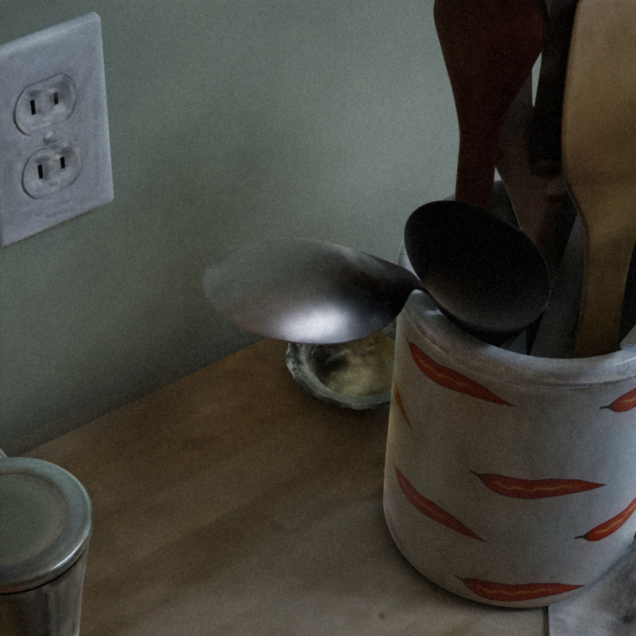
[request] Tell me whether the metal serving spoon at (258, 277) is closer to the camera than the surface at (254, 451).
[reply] Yes.
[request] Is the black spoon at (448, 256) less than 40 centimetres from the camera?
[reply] No.
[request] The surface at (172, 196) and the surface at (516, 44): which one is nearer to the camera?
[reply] The surface at (516, 44).
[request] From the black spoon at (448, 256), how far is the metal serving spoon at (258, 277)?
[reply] 7.9 centimetres.
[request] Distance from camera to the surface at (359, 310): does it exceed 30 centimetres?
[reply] Yes.
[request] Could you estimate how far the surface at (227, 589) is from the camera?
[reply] 85.5 centimetres.
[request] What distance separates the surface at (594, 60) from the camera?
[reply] 75.4 centimetres.
